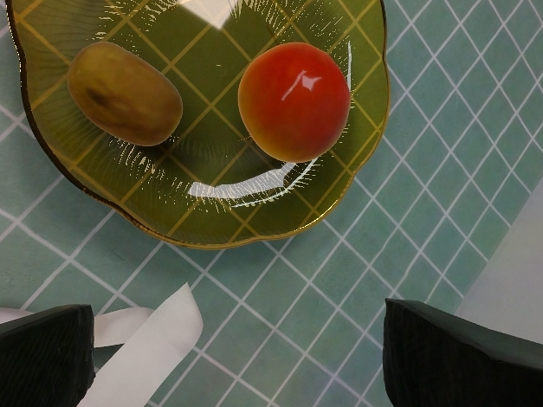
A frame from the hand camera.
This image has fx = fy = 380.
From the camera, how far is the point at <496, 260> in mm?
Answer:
403 millimeters.
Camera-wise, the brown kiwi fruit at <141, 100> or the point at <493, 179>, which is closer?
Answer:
The brown kiwi fruit at <141, 100>.
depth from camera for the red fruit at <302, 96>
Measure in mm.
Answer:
219 millimeters.
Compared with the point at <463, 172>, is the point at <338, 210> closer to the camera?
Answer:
Yes.
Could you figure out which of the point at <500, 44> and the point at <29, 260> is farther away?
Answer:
The point at <500, 44>.
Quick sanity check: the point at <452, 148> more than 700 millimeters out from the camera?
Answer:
No.
